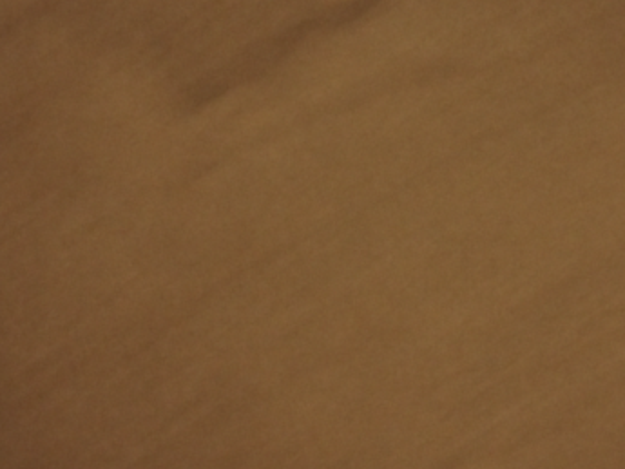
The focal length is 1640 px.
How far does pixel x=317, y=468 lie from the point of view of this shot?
27.8 cm
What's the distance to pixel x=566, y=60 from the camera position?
24.8 cm
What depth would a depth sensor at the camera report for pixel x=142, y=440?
27.6 cm
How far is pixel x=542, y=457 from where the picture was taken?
27.7 cm
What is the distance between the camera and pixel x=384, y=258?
26.2 cm
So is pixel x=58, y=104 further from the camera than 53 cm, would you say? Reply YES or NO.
NO
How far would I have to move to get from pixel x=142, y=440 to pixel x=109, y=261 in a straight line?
3.3 cm
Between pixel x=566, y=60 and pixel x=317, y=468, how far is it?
8.2 cm
